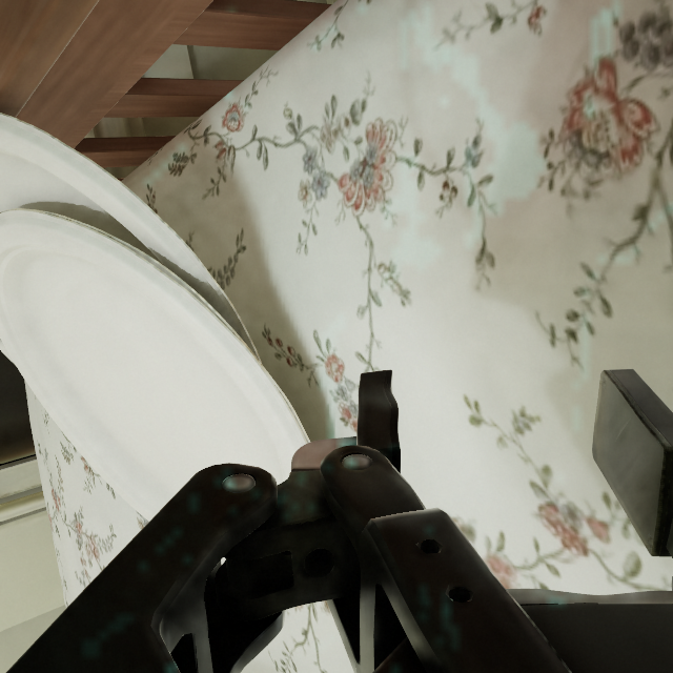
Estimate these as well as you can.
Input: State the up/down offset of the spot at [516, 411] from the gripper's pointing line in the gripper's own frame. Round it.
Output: down 6 cm
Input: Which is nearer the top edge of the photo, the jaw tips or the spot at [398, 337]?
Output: the spot at [398, 337]
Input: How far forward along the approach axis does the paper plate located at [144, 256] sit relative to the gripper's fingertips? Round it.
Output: 17 cm
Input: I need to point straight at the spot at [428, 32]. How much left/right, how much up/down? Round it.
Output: left 0 cm / up 8 cm
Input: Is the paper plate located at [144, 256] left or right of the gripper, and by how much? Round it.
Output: left 12 cm
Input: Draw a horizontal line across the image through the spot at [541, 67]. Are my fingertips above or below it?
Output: below
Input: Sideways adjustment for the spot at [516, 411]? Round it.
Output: right 3 cm
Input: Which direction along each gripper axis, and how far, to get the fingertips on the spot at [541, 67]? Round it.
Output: right 3 cm / up 7 cm / forward 13 cm
